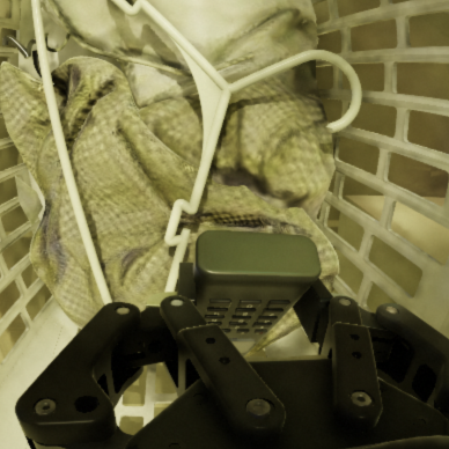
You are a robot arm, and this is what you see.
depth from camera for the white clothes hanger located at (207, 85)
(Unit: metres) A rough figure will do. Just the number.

0.23

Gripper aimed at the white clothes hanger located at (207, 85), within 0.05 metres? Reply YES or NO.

NO

